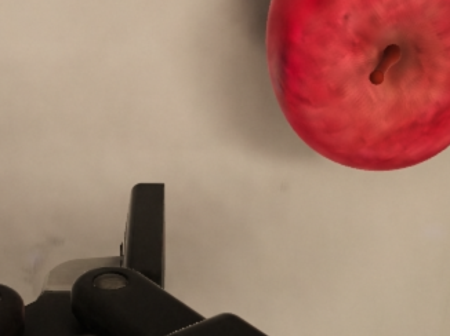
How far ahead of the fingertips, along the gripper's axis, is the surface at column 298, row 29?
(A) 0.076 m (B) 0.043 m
A
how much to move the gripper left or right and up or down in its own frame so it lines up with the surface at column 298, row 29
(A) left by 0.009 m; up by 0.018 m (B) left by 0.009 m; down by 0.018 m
A
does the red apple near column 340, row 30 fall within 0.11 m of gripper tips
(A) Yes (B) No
A
